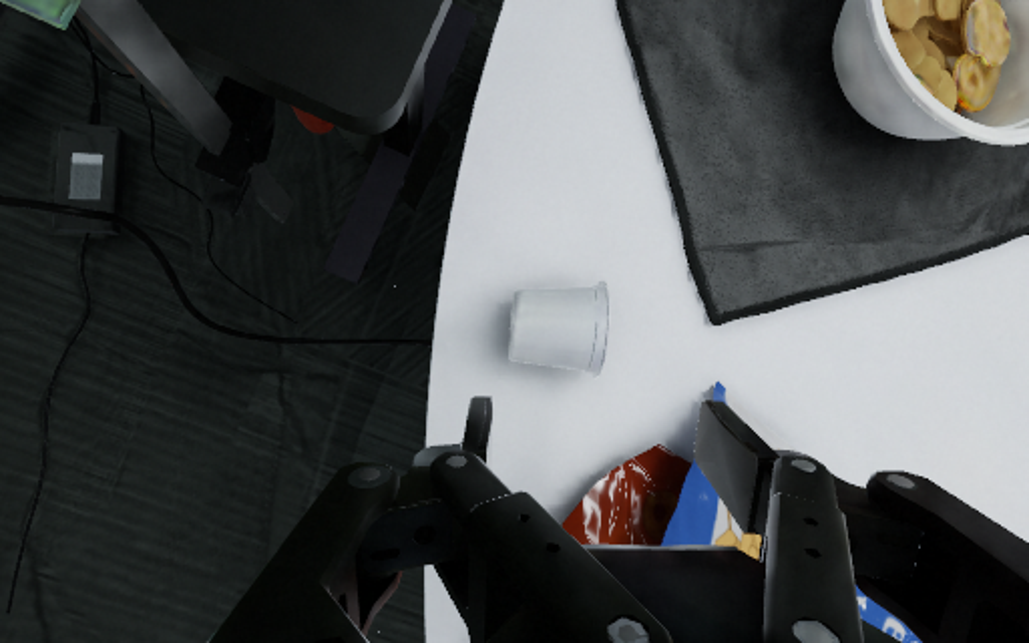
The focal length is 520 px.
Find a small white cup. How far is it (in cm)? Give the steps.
Pixel: (571, 322)
Opposite edges: (510, 323), (608, 330)
Apparent size = sqrt((608 - 510)^2 + (330 - 323)^2) = 98 px
Physical size ≈ 4.7 cm
Distance from the camera = focal length * physical size / apparent size = 520 * 4.7 / 98 = 24.9 cm
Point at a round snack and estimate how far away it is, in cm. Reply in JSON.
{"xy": [979, 87], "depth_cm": 32.1}
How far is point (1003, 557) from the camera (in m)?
0.091
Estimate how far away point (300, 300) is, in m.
0.975
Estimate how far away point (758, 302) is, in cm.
31.2
